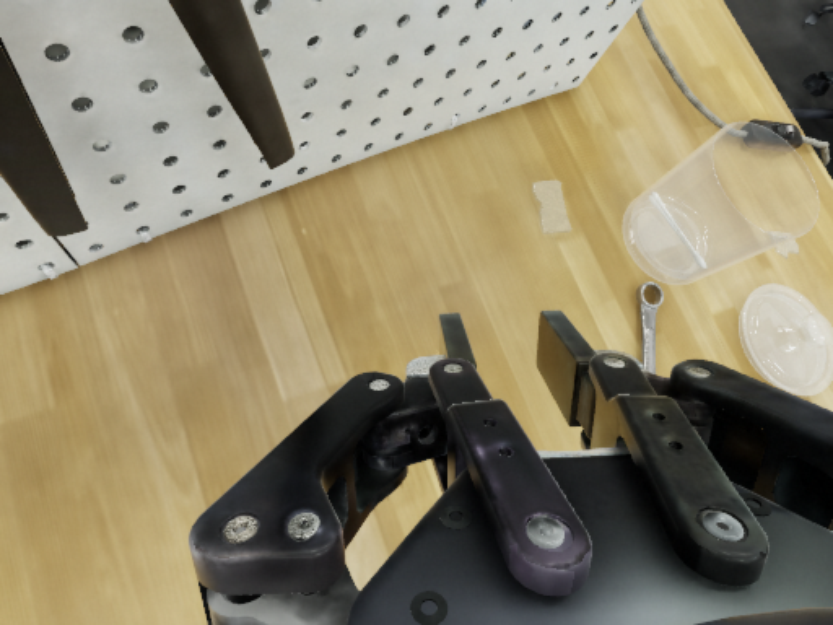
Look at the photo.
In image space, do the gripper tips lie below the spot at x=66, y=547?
No.
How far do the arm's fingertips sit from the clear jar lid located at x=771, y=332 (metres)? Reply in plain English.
0.340 metres away.
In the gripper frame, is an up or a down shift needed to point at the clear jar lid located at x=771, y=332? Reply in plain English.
Shift down.
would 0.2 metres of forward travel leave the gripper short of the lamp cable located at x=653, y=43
yes
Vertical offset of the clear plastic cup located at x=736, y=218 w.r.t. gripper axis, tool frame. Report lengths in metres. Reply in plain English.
Moving 0.008 metres up aligns it.
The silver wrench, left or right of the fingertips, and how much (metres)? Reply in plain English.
0.154 metres to the right.
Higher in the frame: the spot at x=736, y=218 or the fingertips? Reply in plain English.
The spot at x=736, y=218 is higher in the frame.
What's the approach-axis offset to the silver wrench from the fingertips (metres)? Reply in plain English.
About 0.183 metres, forward only.
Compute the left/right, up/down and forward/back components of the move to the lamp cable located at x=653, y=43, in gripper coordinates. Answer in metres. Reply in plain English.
Move 0.198 metres to the right, 0.124 metres up and 0.349 metres forward.
